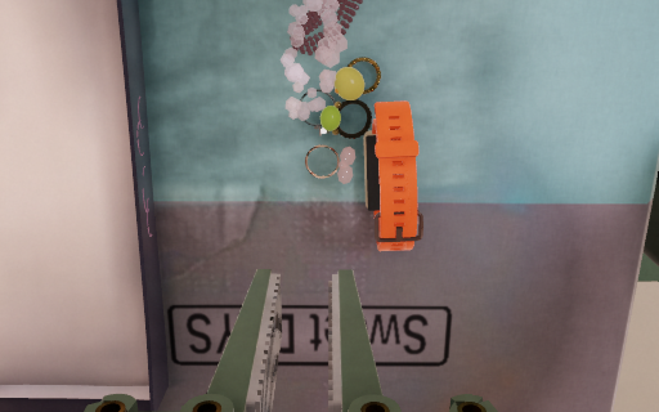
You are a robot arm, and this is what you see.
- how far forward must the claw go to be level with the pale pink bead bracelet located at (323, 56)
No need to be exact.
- Approx. 5 in
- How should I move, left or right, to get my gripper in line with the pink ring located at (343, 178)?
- Right
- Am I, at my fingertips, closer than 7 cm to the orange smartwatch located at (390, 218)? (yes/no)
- No
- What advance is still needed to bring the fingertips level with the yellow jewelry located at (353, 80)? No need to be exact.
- Approx. 5 in
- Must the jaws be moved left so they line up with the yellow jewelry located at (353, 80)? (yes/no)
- No
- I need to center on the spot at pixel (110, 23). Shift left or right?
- Left
